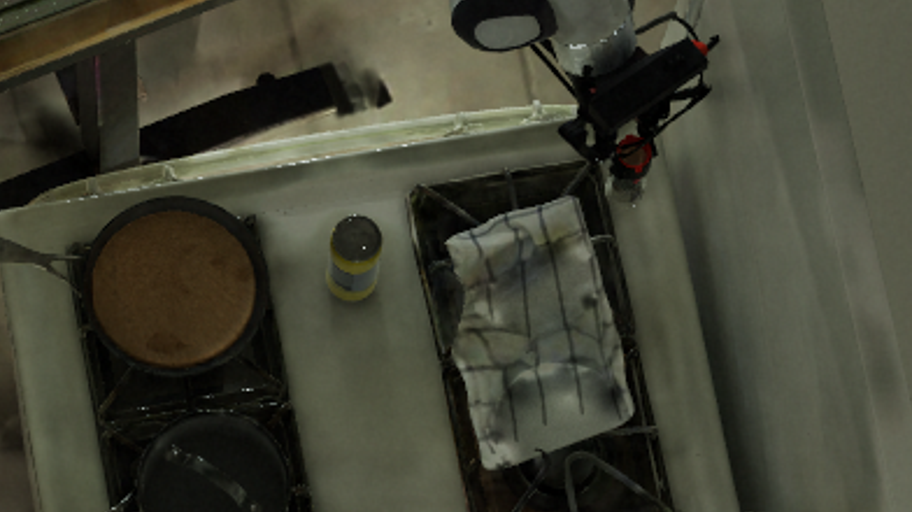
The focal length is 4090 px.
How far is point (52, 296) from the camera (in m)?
4.578
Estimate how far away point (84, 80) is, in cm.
512.7
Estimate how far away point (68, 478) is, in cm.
451.8
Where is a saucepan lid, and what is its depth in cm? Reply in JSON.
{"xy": [233, 478], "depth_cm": 438.4}
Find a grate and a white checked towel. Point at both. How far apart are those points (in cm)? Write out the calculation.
Grate: at (652, 424), depth ≈ 453.2 cm
White checked towel: at (571, 392), depth ≈ 450.4 cm
Difference in the image plane ≈ 10.0 cm
Depth difference = 453.2 − 450.4 = 2.8 cm
Total distance = √(difference in the image plane² + depth difference²) = √(10.0² + 2.8²) = 10.4 cm
